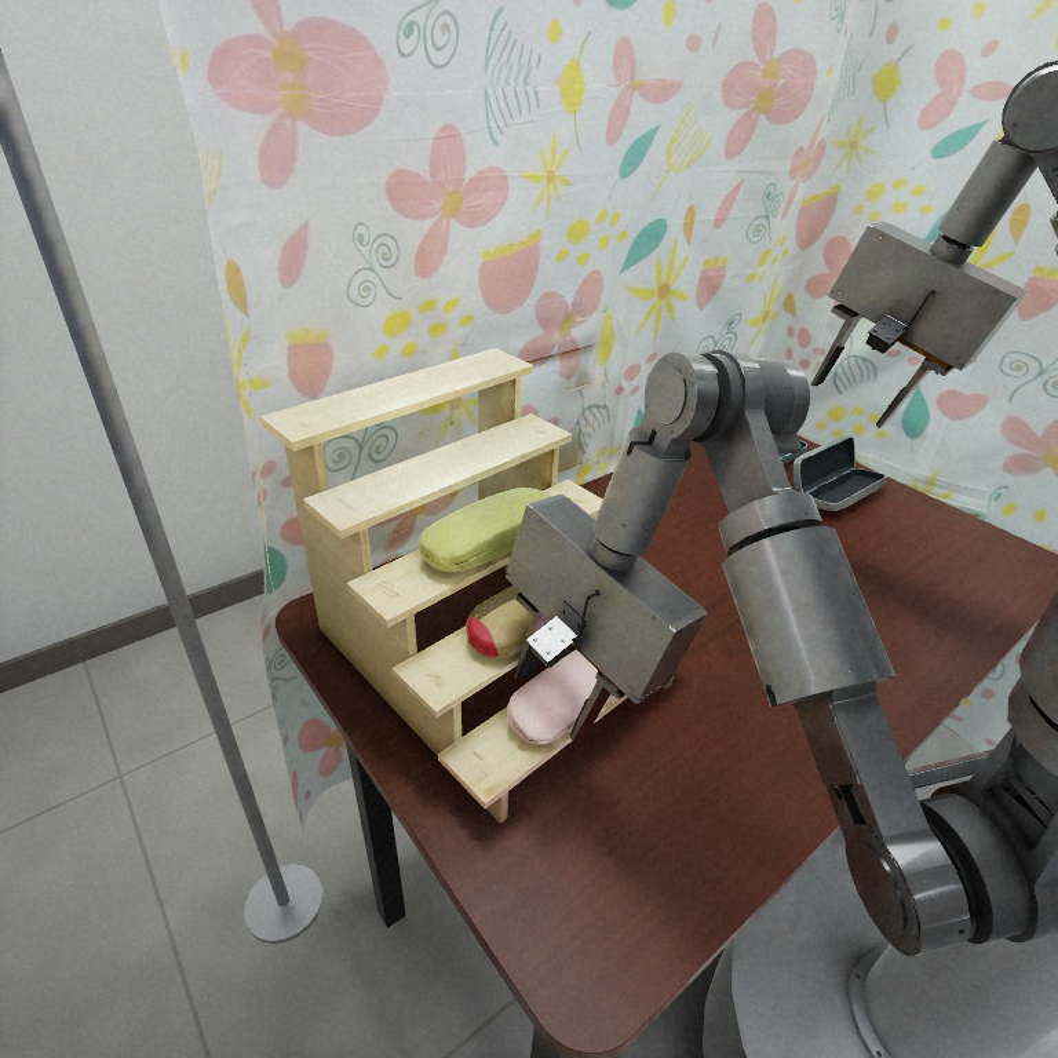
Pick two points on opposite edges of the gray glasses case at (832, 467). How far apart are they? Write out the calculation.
True size ≈ 10.8 cm
Endpoints: (820, 446), (852, 503)
Size in the image = sqrt((852 - 820)^2 + (503 - 446)^2) = 65 px
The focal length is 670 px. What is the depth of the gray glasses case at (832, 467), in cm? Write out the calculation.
Depth = focal length * true size / size in the image = 670 * 10.8 / 65 = 111.3 cm
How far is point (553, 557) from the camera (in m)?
0.556
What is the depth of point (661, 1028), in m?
1.132
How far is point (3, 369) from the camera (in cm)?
134.2
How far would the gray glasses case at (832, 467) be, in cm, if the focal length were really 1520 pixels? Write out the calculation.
Depth = focal length * true size / size in the image = 1520 * 10.8 / 65 = 252.6 cm
